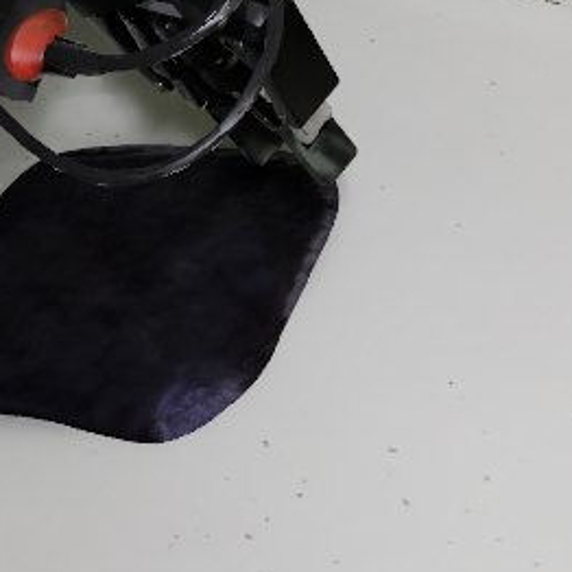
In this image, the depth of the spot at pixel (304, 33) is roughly 113 centimetres.
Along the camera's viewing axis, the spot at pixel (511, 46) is 146 centimetres out.
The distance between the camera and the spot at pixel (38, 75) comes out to 104 centimetres.
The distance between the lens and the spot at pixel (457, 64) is 146 centimetres.
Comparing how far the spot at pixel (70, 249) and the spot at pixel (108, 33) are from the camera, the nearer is the spot at pixel (108, 33).
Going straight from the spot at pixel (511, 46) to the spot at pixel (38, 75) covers 46 centimetres.
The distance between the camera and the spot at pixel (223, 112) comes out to 122 centimetres.
